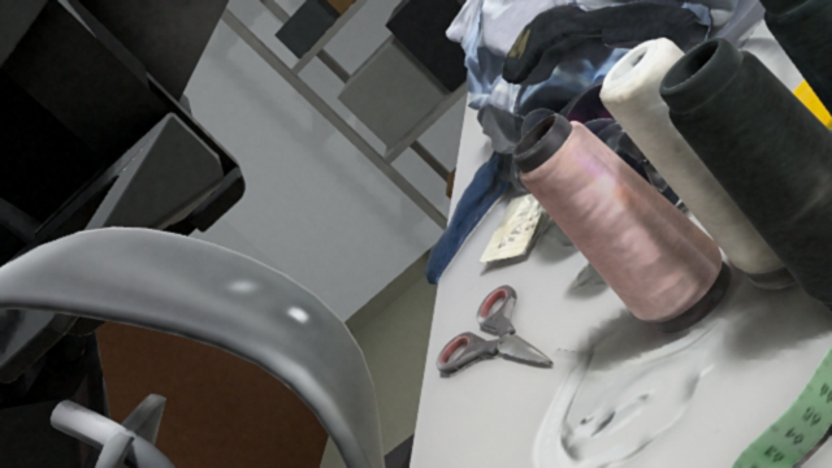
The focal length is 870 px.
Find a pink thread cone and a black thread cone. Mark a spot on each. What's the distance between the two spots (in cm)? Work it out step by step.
Pink thread cone: pixel (684, 258), depth: about 41.5 cm
Black thread cone: pixel (757, 165), depth: about 32.4 cm
Offset in the image plane: about 3.7 cm
Depth offset = 41.5 - 32.4 = 9.1 cm
Total distance = sqrt(offset in the image plane^2 + depth offset^2) = sqrt(3.7^2 + 9.1^2) = 9.8 cm
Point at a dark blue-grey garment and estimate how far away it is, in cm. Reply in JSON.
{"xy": [489, 176], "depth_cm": 83.1}
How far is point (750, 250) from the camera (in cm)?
38.8
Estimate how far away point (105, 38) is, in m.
0.216
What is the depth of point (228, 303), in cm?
9.4
